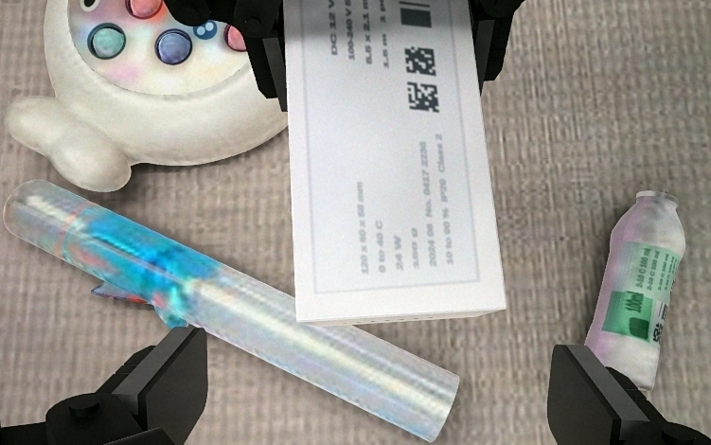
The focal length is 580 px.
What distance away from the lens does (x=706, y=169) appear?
0.397m

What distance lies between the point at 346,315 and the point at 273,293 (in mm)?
196

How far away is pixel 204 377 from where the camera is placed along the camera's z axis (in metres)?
0.145

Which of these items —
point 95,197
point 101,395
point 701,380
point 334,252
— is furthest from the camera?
point 95,197

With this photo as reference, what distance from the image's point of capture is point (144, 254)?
359 mm

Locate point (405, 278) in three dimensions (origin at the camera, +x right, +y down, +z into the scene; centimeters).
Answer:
(1.5, 1.7, 17.2)

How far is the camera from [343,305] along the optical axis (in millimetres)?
171

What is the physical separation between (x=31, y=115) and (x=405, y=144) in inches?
11.56

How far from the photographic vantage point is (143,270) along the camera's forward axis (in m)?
0.357

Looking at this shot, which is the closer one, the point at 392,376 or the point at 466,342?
the point at 392,376

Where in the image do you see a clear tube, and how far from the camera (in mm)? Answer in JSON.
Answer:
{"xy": [194, 300], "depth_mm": 352}

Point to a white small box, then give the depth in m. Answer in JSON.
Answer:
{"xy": [356, 144], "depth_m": 0.181}

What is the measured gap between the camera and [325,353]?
0.341 metres

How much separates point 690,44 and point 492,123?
0.504 ft

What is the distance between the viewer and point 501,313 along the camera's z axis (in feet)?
1.258

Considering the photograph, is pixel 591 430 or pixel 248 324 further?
pixel 248 324

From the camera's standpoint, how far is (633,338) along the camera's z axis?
1.104ft

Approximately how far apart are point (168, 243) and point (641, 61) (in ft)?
1.147

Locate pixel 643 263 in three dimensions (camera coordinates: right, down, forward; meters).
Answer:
(0.171, 0.025, 0.346)
